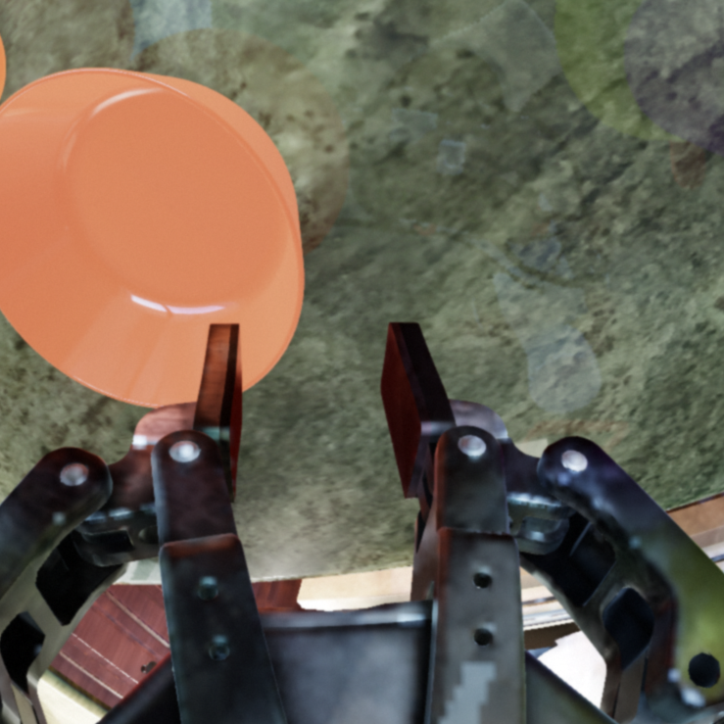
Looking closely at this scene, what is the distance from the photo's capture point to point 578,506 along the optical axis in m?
0.095

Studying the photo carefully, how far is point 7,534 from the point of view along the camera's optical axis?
0.075 m

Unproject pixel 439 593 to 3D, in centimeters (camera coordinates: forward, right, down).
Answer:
(7.5, 1.1, 3.1)

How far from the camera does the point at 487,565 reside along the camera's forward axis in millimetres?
78

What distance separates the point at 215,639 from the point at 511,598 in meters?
0.039

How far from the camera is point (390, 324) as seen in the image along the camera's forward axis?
0.136 metres

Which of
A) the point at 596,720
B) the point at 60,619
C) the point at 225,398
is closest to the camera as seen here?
the point at 596,720

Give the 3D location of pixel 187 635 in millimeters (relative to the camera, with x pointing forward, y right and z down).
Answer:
(65, -20, 35)

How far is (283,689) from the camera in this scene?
2.65 inches

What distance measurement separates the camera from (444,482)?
3.74 inches

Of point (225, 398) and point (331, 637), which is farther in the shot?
point (225, 398)

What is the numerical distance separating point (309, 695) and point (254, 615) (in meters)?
0.013

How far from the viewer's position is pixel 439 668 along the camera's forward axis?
0.066m

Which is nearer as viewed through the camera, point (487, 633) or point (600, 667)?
point (487, 633)

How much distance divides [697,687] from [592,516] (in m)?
0.035

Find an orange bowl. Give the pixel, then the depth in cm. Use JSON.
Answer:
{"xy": [110, 297], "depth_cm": 21.7}

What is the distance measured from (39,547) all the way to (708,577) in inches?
4.13

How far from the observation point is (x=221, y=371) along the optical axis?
0.116 metres
